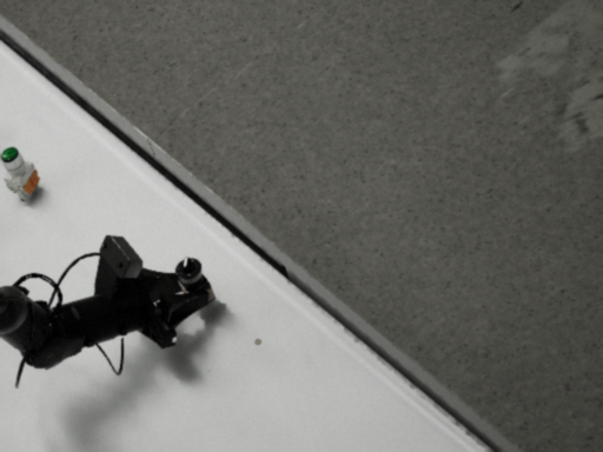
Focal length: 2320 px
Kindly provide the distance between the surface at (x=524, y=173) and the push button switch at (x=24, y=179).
2 feet
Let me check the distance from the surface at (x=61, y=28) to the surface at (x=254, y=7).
1 foot
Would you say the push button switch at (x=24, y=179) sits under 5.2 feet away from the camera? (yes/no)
no
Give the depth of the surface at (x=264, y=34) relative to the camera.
10 feet
